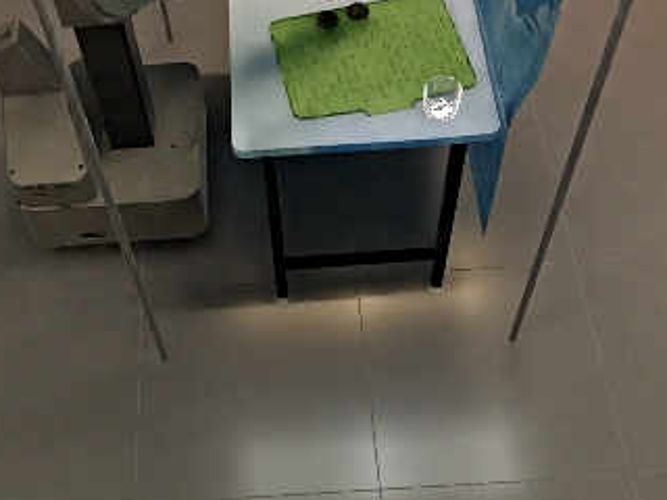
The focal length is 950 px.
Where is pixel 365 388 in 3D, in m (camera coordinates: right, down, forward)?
(0.081, 0.358, 2.468)

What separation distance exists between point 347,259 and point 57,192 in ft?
2.563

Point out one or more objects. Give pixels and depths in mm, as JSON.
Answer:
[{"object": "green drying mat", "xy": [353, 53], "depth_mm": 2088}]

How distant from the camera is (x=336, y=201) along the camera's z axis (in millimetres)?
2783

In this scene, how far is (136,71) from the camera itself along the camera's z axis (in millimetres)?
2361

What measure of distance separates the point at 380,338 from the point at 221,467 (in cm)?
54.0

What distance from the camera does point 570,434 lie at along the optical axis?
240.5cm

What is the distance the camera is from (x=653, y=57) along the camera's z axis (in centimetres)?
307.0

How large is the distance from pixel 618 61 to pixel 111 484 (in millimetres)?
2005

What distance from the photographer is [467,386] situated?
2.472 metres

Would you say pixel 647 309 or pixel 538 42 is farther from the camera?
pixel 647 309

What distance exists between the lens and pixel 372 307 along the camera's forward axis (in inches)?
102.17

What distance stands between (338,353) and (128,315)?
1.932 feet

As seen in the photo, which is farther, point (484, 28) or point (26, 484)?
point (26, 484)

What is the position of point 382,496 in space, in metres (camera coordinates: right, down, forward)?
(0.116, 0.597, 2.319)

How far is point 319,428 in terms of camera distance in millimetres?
2411

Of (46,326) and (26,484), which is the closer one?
(26,484)

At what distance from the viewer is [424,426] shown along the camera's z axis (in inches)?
95.08
